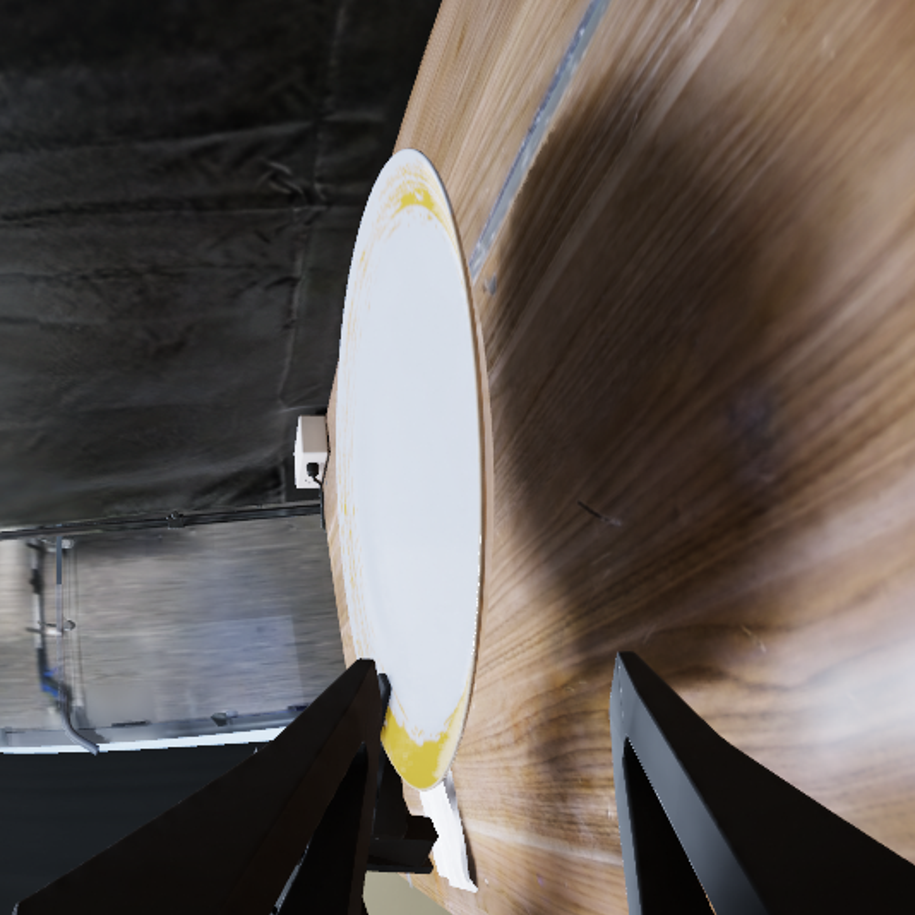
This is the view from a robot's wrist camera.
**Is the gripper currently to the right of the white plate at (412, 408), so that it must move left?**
Yes

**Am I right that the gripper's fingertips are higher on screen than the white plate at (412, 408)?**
No

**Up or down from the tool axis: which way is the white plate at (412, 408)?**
down

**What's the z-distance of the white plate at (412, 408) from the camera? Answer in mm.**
272

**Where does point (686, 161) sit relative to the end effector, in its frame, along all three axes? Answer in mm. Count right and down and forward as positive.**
68, -87, 166

